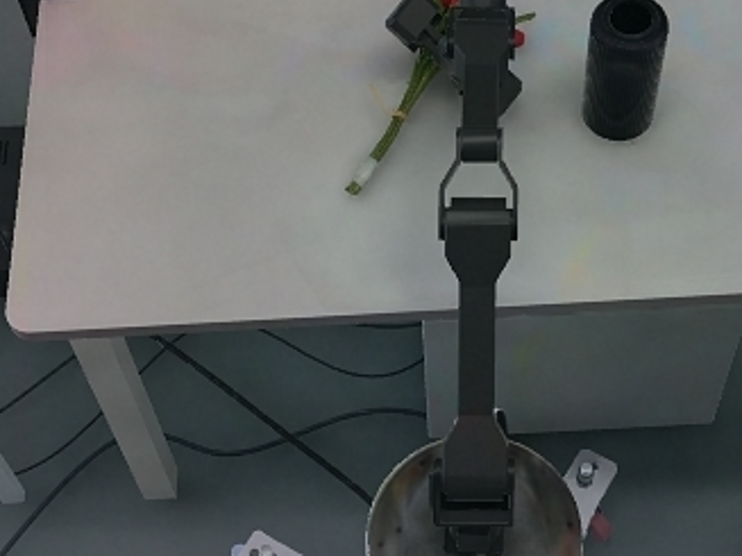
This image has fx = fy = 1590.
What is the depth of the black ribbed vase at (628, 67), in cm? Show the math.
True size ~ 9.3 cm
Opposite edges: (585, 62), (662, 71)
Size in the image = sqrt((662 - 585)**2 + (71 - 62)**2) = 78 px
Depth = focal length * true size / size in the image = 1590 * 9.3 / 78 = 189.6 cm
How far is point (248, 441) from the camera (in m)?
2.60
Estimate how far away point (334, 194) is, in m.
1.97
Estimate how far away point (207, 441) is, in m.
2.60
